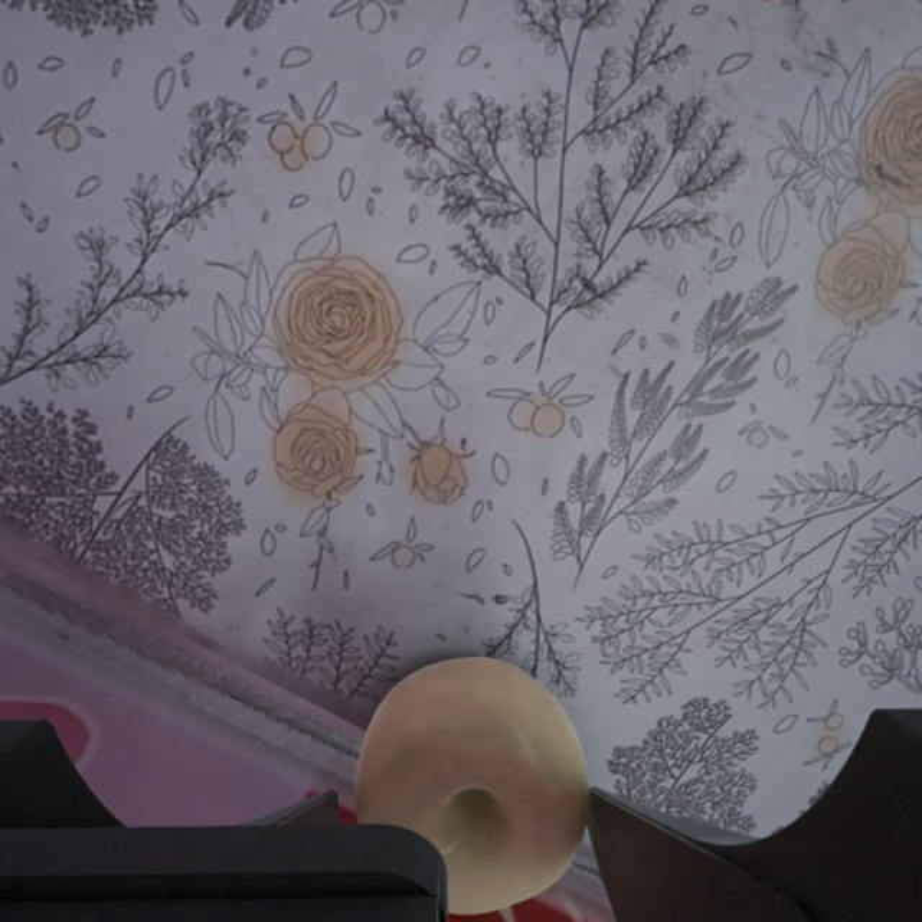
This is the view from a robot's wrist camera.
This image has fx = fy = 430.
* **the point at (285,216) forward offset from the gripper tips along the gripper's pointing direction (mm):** 37
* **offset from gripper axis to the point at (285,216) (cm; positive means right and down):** -5.2, -17.2
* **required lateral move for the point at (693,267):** right
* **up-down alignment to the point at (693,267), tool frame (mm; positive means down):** -157
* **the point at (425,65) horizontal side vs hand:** left
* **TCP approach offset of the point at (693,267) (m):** 0.035
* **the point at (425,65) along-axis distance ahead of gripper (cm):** 4.0
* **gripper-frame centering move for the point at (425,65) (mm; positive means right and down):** -10, -213
